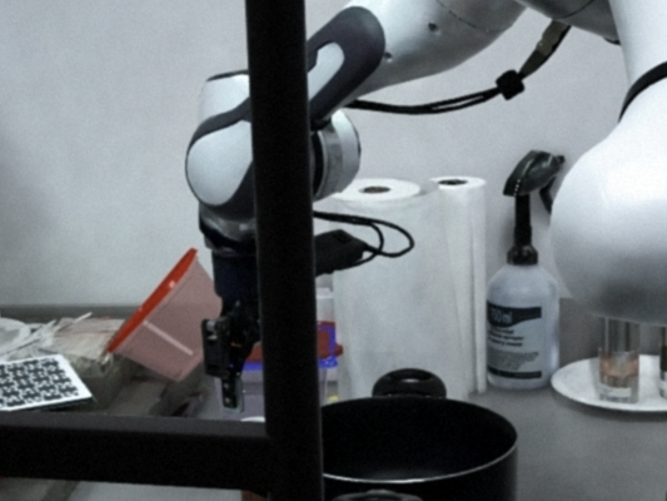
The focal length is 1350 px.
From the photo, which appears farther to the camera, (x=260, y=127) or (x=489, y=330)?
(x=489, y=330)

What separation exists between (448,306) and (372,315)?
10.1 cm

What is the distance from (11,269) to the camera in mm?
1934

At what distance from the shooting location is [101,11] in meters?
1.844

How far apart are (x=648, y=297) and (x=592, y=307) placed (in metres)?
0.035

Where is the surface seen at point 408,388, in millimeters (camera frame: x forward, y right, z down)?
(1480, 82, 151)

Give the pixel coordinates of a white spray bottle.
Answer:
(536, 322)

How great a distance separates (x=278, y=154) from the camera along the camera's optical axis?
21.22 inches

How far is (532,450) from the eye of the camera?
1582 mm

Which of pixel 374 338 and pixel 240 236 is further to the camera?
pixel 374 338

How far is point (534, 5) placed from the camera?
3.291ft

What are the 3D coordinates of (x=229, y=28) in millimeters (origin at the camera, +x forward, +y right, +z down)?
(1835, -141, -301)

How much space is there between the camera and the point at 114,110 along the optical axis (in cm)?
187.2

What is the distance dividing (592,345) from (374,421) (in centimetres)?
51.6

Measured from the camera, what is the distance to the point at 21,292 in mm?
1941

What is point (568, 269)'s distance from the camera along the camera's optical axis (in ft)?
2.476

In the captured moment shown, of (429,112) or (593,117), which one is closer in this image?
(429,112)

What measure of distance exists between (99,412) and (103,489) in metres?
0.142
